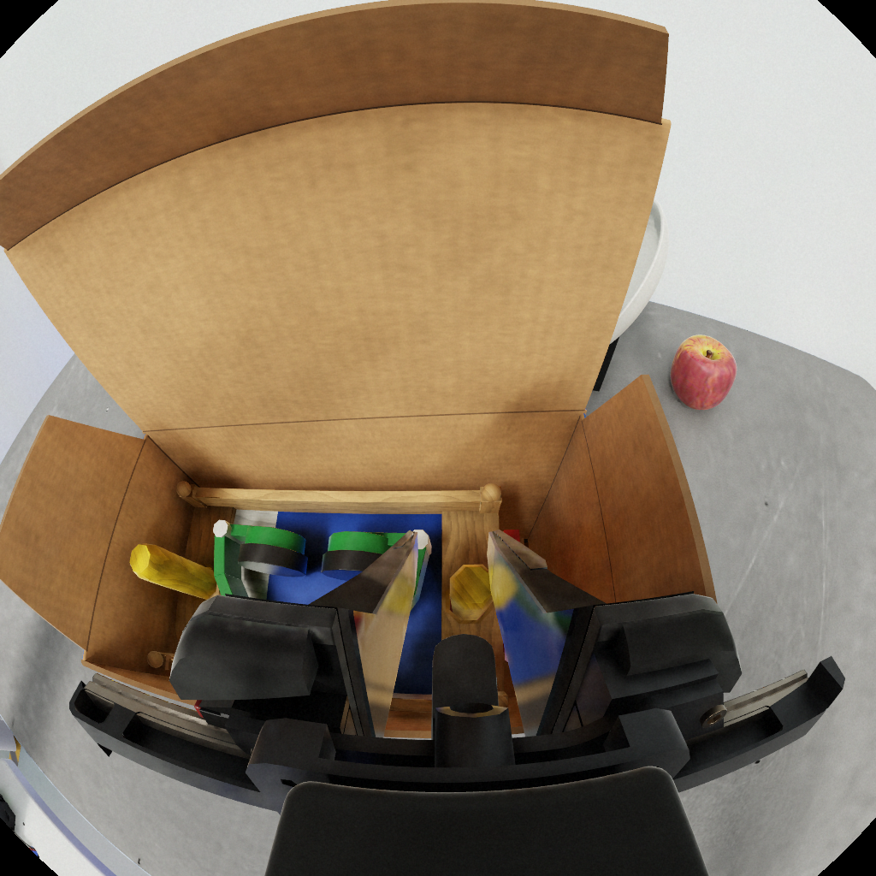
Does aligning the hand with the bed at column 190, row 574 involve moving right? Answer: no
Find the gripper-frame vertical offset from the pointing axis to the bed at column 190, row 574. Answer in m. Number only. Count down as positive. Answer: +0.037
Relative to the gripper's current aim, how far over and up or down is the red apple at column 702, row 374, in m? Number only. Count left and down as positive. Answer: (-0.241, -0.042)
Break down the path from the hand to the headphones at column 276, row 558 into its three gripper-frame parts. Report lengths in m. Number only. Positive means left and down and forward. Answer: (+0.078, +0.024, +0.021)
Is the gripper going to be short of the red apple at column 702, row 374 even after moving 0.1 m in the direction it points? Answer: yes
